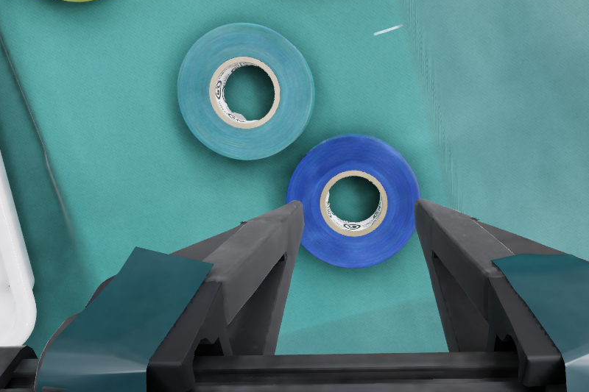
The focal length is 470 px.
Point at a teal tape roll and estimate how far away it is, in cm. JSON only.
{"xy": [195, 73], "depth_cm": 25.0}
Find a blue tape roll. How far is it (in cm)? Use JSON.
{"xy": [386, 160], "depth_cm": 25.8}
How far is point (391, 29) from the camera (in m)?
0.265
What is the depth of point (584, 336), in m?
0.078
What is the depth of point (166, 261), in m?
0.097
